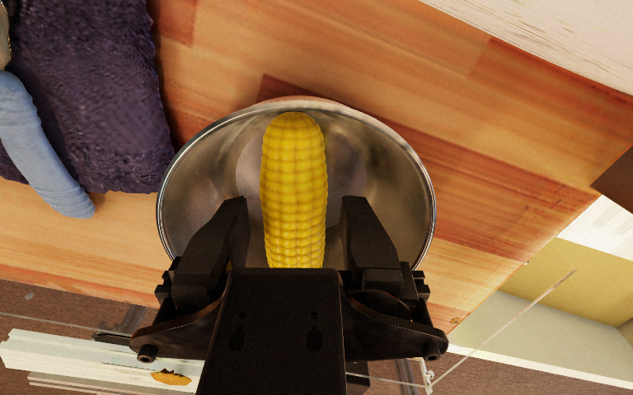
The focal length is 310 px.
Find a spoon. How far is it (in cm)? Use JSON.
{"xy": [49, 169], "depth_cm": 14.2}
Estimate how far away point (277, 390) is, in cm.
5.6
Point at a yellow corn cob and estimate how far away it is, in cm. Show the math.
Position in the image: (291, 192)
Opposite edges: (259, 190), (327, 190)
Size in the image = 327 - 259 = 68 px
Physical size ≈ 3.0 cm
Distance = focal length × physical size / size in the image = 310 × 3.0 / 68 = 13.7 cm
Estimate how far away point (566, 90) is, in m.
0.142
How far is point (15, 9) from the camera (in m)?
0.111
